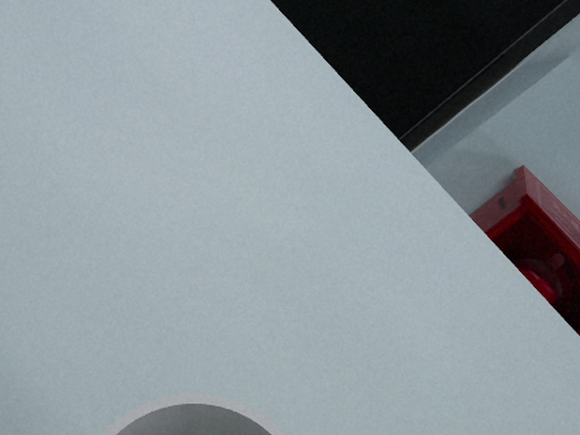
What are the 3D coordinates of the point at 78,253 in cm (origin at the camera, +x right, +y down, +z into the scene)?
(-7.5, 1.3, 27.0)

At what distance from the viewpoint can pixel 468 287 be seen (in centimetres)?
54.5

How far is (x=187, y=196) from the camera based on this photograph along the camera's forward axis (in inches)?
13.67

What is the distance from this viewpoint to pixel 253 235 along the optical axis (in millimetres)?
371

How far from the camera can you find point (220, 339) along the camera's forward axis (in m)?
0.303

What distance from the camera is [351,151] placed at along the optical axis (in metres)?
0.545

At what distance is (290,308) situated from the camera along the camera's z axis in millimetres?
355

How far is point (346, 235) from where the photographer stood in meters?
0.450

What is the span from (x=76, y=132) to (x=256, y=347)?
11.5 centimetres

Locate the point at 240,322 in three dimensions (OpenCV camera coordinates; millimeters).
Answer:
(-21, 42, 319)

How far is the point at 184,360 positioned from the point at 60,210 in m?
0.070

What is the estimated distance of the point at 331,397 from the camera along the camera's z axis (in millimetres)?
336

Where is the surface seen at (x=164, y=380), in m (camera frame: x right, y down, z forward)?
(-0.043, 0.055, 0.265)

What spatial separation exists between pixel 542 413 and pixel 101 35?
343 mm

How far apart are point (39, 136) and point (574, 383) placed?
43.3 cm

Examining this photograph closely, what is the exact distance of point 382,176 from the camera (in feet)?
1.837

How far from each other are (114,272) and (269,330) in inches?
3.19

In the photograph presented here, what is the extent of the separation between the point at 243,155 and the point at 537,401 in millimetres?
242
